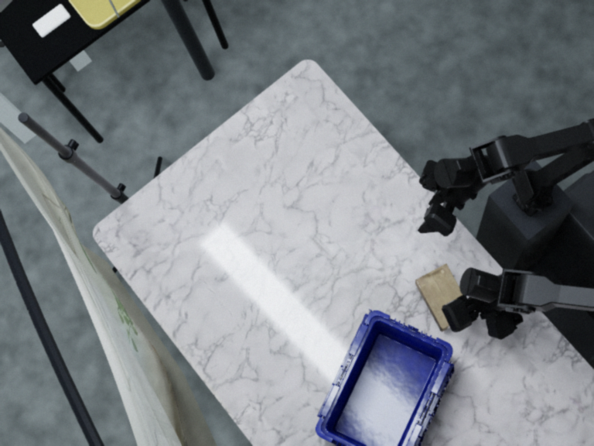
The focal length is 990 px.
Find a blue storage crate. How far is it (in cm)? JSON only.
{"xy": [382, 399], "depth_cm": 224.1}
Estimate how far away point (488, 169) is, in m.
1.921
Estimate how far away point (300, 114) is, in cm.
243.8
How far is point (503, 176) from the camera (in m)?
1.904
